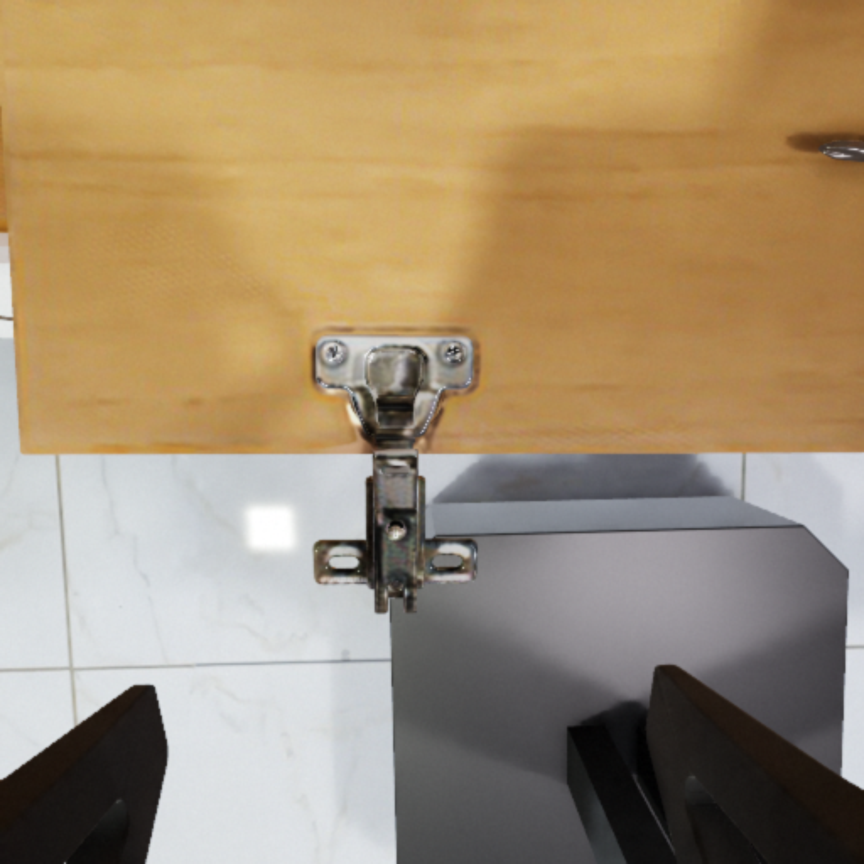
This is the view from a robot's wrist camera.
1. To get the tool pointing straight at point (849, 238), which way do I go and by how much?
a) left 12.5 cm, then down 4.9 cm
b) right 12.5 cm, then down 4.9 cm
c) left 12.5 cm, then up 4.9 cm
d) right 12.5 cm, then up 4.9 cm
d)
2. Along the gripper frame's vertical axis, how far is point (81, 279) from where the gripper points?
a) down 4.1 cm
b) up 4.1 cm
b)
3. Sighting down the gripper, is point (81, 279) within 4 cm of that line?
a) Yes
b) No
b)
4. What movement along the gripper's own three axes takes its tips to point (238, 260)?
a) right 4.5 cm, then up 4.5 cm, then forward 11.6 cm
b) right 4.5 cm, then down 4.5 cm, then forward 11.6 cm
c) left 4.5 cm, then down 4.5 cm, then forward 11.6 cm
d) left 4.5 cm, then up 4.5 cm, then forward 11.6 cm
d)
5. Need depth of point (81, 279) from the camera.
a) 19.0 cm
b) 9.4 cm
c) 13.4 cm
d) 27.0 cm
a)
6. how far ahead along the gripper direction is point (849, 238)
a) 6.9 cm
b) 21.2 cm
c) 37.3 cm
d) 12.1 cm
d)
